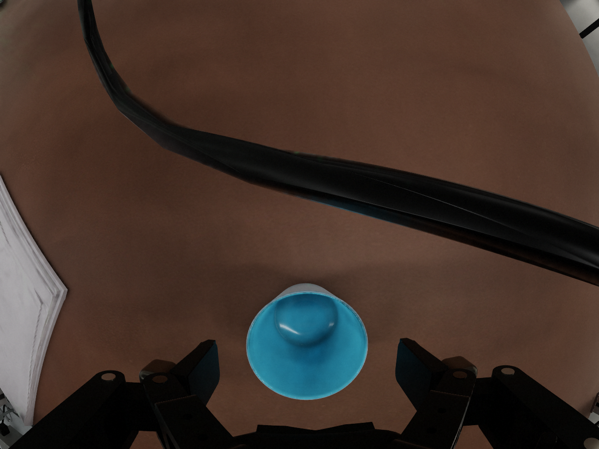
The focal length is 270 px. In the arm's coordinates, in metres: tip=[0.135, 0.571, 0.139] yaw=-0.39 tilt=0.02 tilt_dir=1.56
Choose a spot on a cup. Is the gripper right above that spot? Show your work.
Cup: at (324, 343)
Going straight down, the gripper lands at: (305, 307)
Gap right in the image ≈ 0.016 m
Gap up in the image ≈ -0.031 m
Image right, in the arm's axes = (cos(yaw), sin(yaw)) = (cos(-0.39), sin(-0.39)) = (0.925, -0.380)
Image up, in the arm's axes = (-sin(yaw), cos(yaw)) = (0.380, 0.925)
Move = gap right × image right + gap up × image up = 0.016 × (0.925, -0.380) + (-0.031) × (0.380, 0.925) = (0.003, -0.035) m
New position = tip + move = (0.135, 0.571) + (0.003, -0.035) = (0.138, 0.536) m
Distance to move = √(0.003² + (-0.035)²) = 0.035 m
Lined up (within 0.02 m)? 0.035 ≥ 0.02, so no
